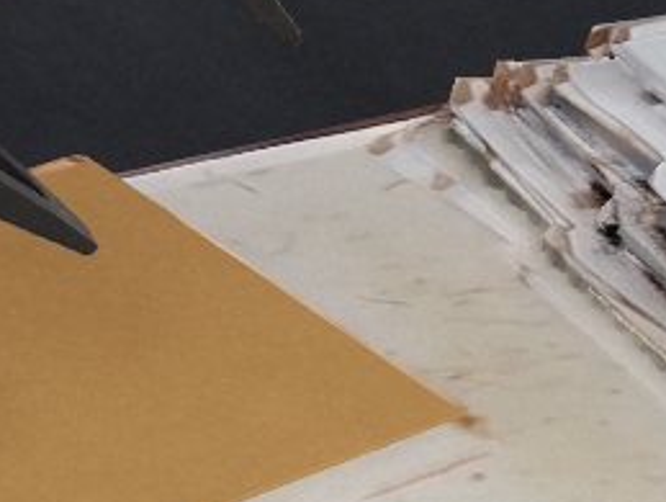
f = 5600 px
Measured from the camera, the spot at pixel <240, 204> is 4.6 ft away.
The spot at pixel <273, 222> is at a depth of 4.6 ft.
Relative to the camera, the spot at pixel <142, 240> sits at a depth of 4.5 ft.
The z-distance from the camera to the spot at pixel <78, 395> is 4.3 ft.
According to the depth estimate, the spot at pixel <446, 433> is 4.3 ft from the camera.
